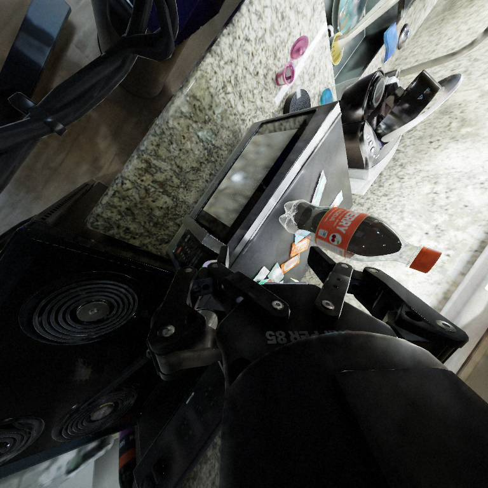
Could you tell me whether the cola bottle at pixel (306, 216) would fit into a gap 17 centimetres wide? (yes/no)
yes
